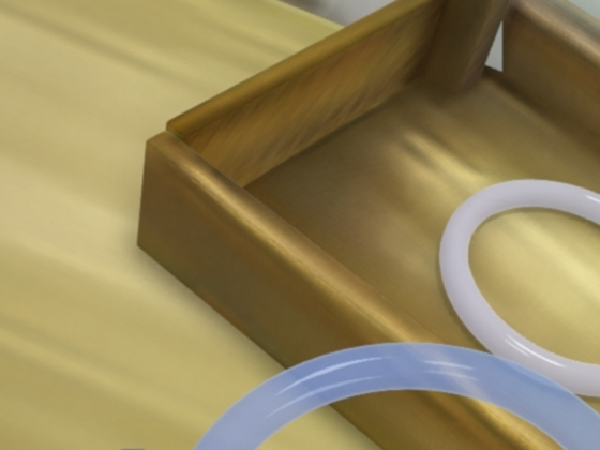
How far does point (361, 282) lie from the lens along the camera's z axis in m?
0.211

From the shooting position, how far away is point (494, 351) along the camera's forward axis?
241 millimetres

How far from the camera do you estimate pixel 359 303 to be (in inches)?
8.16

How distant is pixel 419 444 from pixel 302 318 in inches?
1.48

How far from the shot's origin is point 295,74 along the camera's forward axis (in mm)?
256

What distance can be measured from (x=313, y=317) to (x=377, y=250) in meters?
0.049

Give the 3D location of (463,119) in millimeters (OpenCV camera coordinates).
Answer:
(51, -33, 307)

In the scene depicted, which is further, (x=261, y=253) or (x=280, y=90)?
(x=280, y=90)

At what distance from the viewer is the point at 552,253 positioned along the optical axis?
0.273m

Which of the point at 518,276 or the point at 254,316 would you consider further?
the point at 518,276

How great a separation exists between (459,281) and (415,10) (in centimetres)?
8.6

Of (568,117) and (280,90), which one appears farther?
(568,117)

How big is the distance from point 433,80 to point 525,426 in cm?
15.0

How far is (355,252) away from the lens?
0.260 metres

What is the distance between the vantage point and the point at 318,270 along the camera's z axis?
8.33 inches

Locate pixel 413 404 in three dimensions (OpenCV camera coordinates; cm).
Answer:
(2.4, 3.8, 21.0)

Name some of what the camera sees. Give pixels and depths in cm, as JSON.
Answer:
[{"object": "lilac bracelet", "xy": [573, 372], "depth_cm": 23.5}]

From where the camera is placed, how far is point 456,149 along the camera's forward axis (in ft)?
0.973
